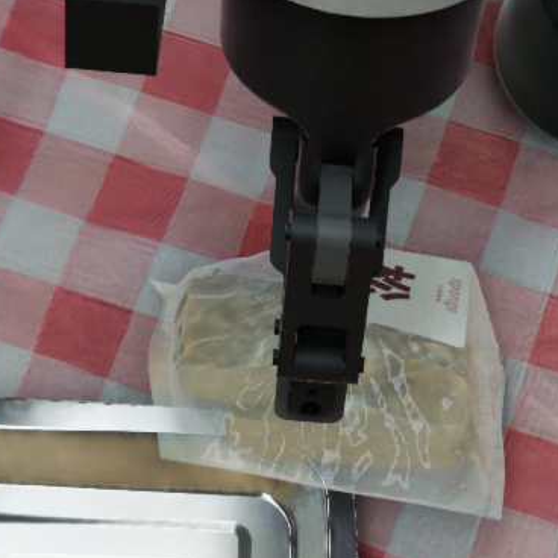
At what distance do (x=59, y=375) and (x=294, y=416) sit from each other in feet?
0.592

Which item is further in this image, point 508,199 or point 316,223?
point 508,199

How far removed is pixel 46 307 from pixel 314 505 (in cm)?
13.2

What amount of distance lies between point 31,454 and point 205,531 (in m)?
0.071

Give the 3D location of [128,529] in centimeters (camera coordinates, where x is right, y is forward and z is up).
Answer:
(-5.6, 84.5, -9.3)

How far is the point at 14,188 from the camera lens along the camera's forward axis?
90.2 cm

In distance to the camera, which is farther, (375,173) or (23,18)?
(23,18)

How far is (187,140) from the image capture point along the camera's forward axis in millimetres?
916

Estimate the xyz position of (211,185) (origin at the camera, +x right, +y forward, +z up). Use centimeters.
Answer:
(-2.7, 90.9, 3.7)

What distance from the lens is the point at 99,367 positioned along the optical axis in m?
0.873

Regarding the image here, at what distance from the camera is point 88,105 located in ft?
3.018

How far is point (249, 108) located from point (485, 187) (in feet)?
0.329

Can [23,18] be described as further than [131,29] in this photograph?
Yes

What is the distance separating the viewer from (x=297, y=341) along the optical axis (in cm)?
67.2

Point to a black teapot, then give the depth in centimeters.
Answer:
(531, 21), 89.7 centimeters

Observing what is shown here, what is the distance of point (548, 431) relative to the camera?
2.869 ft

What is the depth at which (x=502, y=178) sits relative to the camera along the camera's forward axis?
91.9 cm

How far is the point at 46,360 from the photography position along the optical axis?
87.3cm
